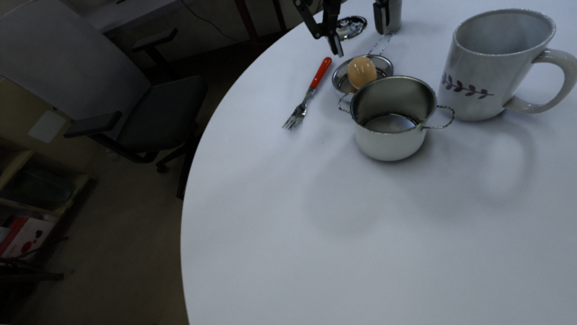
Give me the depth of the steel pot at pixel (389, 127).
approx. 32.1 cm
Is the red handled fork at pixel (315, 82) further back in the scene than the white mug at pixel (506, 36)? (yes/no)
yes
Estimate the true distance between the spot at (216, 313) and the red handled fork at pixel (315, 82).
approx. 39.8 cm
Tell me: the spot at (204, 254) or the spot at (266, 30), which is nearer the camera?
the spot at (204, 254)
What's the depth to the spot at (106, 142)?
approx. 93.9 cm
Please tell me the depth of the spot at (216, 313) as seen from the camera.
approx. 26.9 cm
Depth estimate for the spot at (355, 51), please.
approx. 43.8 cm
How far back from the lens is the spot at (353, 285)?
approx. 23.7 cm
